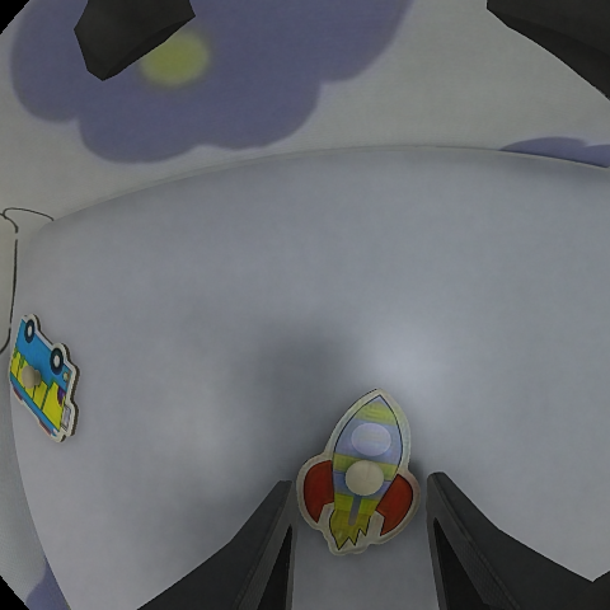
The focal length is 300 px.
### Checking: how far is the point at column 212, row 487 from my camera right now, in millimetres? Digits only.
100

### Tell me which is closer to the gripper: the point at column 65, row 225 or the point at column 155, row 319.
point at column 155, row 319

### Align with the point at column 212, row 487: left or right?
left

